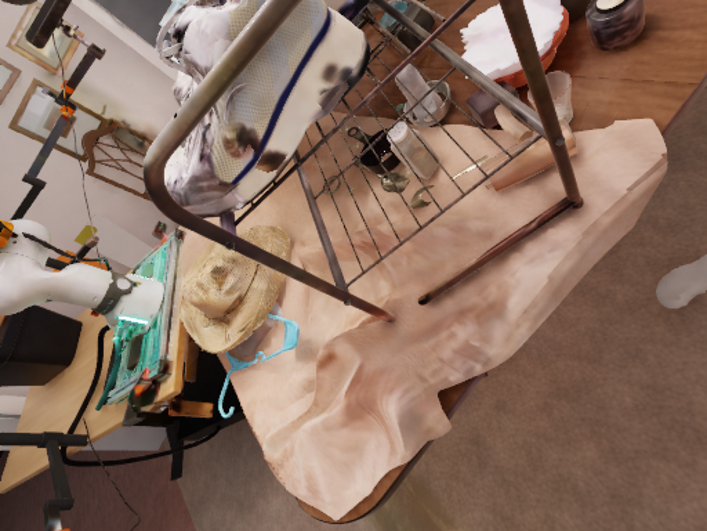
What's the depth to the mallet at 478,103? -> It's roughly 57.3 cm from the lens.
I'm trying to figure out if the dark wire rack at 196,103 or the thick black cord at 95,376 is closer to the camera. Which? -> The closer one is the dark wire rack.
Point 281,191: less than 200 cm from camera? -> Yep
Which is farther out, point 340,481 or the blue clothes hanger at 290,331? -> I'd go with the blue clothes hanger at 290,331.
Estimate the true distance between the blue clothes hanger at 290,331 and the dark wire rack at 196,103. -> They're about 45.0 cm apart.
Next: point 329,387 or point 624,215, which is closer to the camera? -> I'd say point 624,215.
